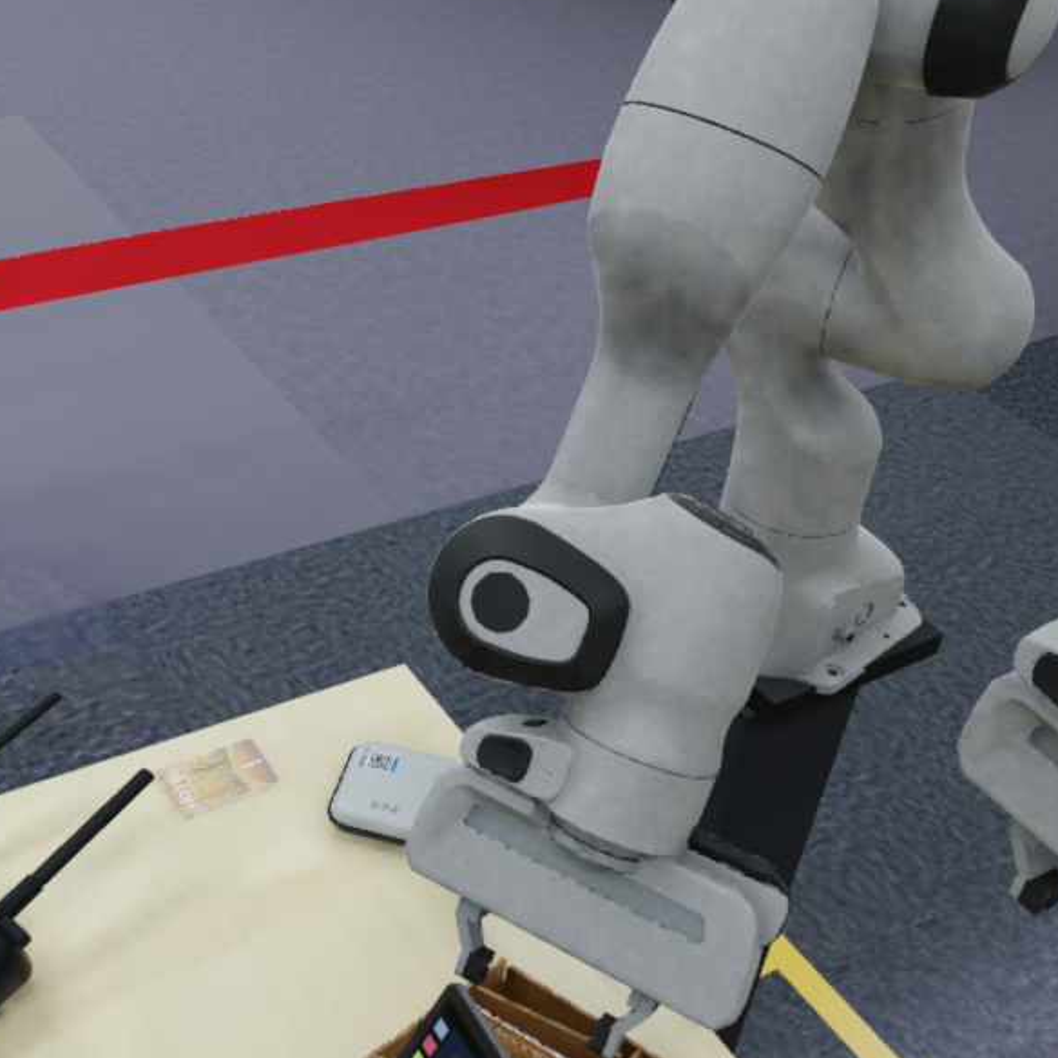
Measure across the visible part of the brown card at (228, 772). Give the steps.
Physical size ≈ 8.5 cm
Edges: (165, 794), (266, 759)
Size in pixels = √((266 - 165)² + (794 - 759)²) = 107 px
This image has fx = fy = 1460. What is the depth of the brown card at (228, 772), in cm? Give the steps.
Distance from the camera = focal length × physical size / size in pixels = 1460 × 8.5 / 107 = 116.0 cm
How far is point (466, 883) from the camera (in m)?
0.82
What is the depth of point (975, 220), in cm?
100.9
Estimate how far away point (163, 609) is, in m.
2.45
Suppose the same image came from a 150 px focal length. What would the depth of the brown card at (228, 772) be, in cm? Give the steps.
Distance from the camera = focal length × physical size / size in pixels = 150 × 8.5 / 107 = 11.9 cm
